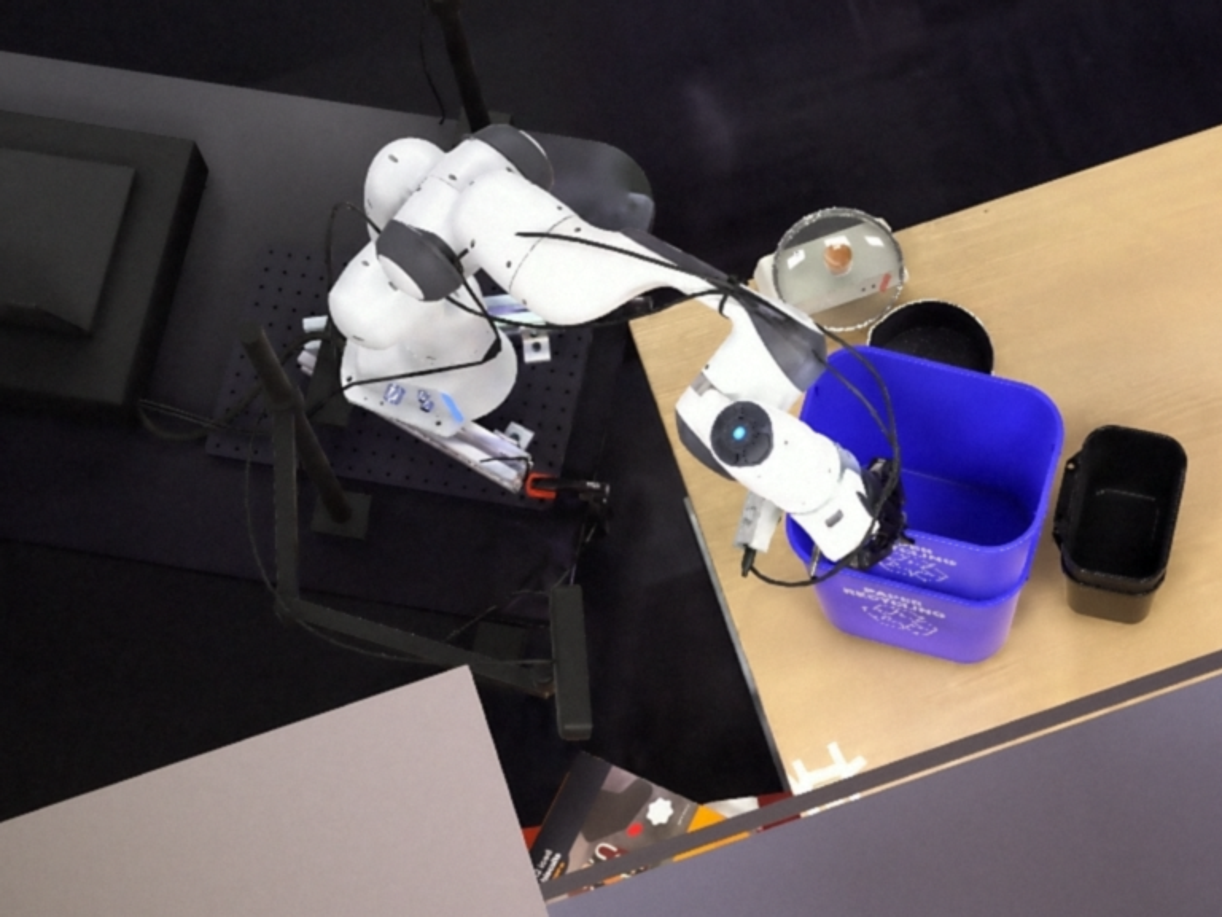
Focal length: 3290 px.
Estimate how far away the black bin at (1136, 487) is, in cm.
411.2
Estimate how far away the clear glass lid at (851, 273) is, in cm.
434.4
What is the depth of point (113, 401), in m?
4.180
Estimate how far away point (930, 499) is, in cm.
390.9
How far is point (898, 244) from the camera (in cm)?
420.6
